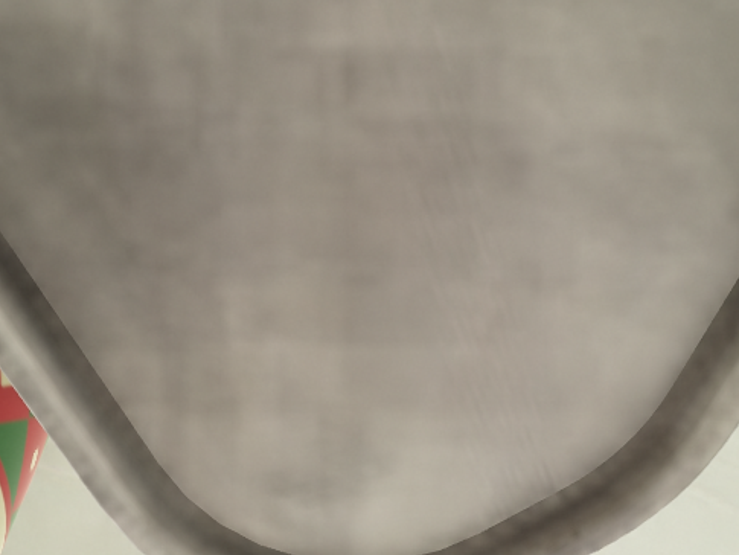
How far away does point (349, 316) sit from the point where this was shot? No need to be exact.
0.07 m
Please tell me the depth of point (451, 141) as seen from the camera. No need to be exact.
0.06 m
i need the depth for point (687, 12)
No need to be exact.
0.06 m
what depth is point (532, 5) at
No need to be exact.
0.06 m
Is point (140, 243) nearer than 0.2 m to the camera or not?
yes
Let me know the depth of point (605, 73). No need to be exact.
0.06 m
